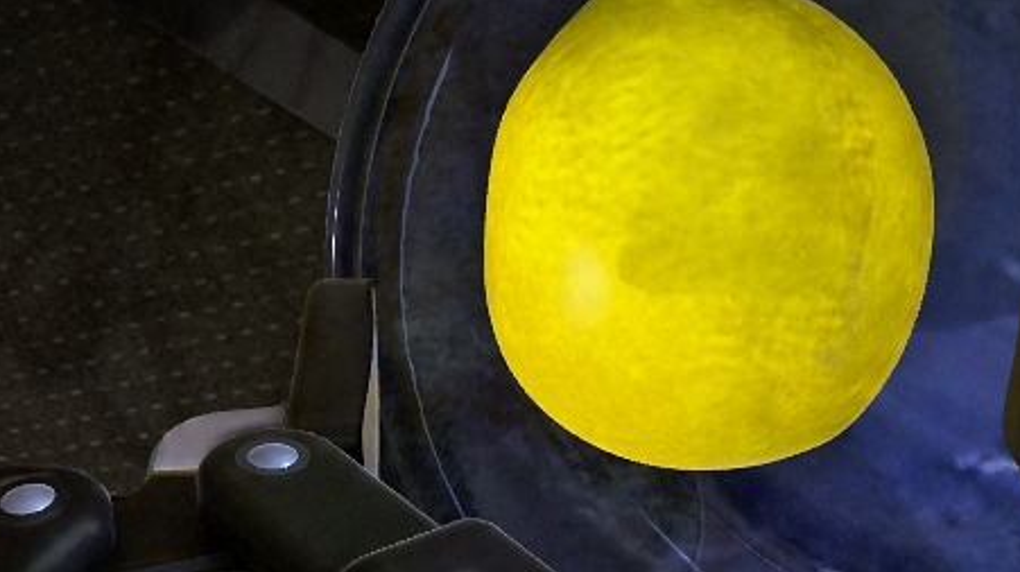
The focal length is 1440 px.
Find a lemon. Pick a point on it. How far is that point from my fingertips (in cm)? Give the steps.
Where the fingertips would meet: at (688, 320), depth: about 17.5 cm
Lemon: at (711, 195), depth: about 18.0 cm
Ahead = object depth - fingertip depth = 18.0 - 17.5 = 0.5 cm
Right of the fingertips: about 0.3 cm
Down from the fingertips: about -1.5 cm
Distance = sqrt(ahead^2 + right^2 + down^2) = sqrt(0.5^2 + 0.3^2 + (-1.5)^2) = 1.6 cm
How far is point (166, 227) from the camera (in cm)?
119.9
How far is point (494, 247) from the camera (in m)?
0.20
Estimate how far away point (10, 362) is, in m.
1.29
